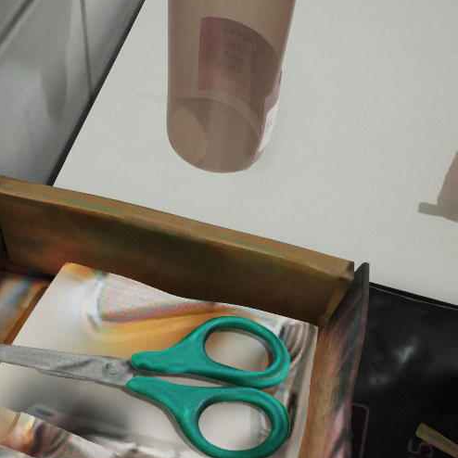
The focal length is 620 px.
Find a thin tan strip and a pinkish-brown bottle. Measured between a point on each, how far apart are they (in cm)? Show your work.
Thin tan strip: pixel (452, 447), depth ≈ 26.9 cm
Pinkish-brown bottle: pixel (232, 104), depth ≈ 31.5 cm
Difference across the image ≈ 18.5 cm
Depth difference = 31.5 − 26.9 = 4.6 cm
Straight-line distance = √(difference across the image² + depth difference²) = √(18.5² + 4.6²) = 19.1 cm
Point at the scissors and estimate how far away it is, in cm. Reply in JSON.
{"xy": [77, 364], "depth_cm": 25.5}
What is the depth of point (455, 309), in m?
0.302
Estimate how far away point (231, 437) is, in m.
0.244
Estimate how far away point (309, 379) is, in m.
0.256
